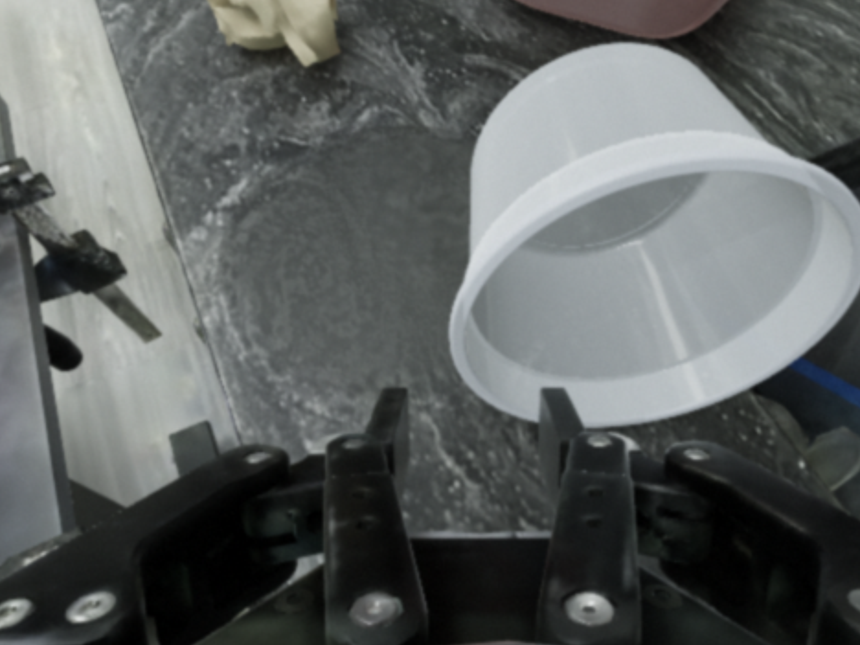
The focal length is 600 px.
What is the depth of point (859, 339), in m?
0.527
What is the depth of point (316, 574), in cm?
8.8
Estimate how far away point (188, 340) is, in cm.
120.7
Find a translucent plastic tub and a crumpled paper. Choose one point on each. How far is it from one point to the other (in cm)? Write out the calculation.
Translucent plastic tub: at (675, 225), depth ~ 24.1 cm
Crumpled paper: at (298, 13), depth ~ 29.9 cm
Offset across the image ~ 20.5 cm
Depth offset = 29.9 - 24.1 = 5.8 cm
Straight-line distance = sqrt(offset across the image**2 + depth offset**2) = sqrt(20.5**2 + 5.8**2) = 21.3 cm
